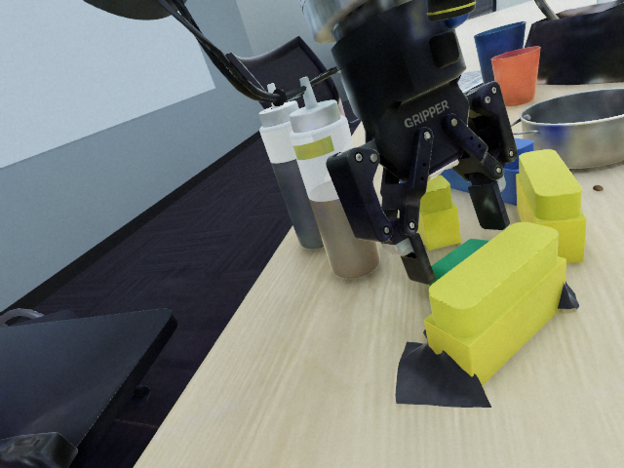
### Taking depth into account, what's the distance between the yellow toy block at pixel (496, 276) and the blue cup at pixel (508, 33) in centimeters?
about 63.8cm

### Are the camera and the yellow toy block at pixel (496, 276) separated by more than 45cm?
no

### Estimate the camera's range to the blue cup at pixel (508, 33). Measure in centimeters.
about 63.9cm

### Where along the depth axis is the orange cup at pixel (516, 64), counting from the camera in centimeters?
about 60.3cm

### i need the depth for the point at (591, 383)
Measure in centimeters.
about 19.0cm

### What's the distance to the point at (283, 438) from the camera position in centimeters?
about 21.4cm

